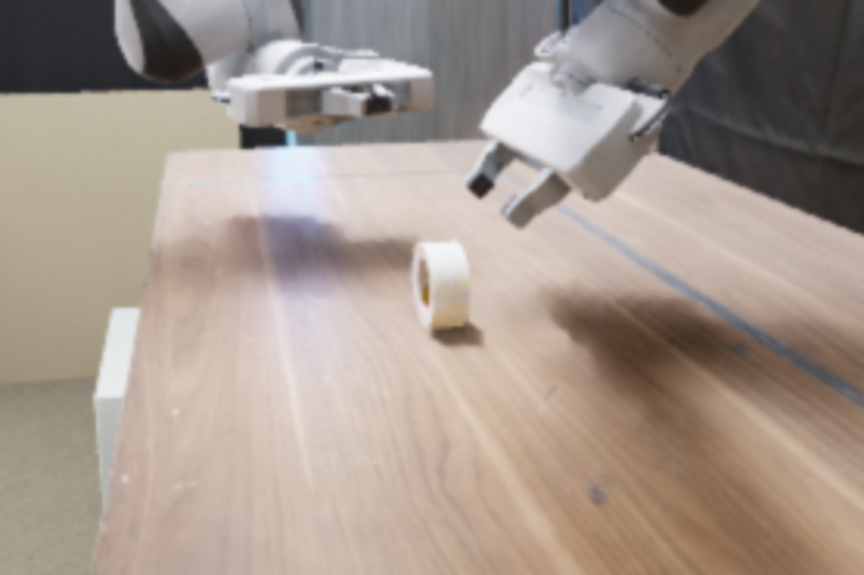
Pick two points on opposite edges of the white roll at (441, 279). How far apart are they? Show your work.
True size ~ 6.2 cm
Edge pixels: (441, 243), (441, 325)
Size in pixels = 325 - 243 = 82 px
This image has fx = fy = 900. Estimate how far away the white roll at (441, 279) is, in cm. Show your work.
Depth = focal length * true size / size in pixels = 900 * 6.2 / 82 = 68.0 cm
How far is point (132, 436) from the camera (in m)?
0.55
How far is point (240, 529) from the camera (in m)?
0.45
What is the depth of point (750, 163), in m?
1.15
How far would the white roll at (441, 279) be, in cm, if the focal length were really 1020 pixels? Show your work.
Depth = focal length * true size / size in pixels = 1020 * 6.2 / 82 = 77.1 cm
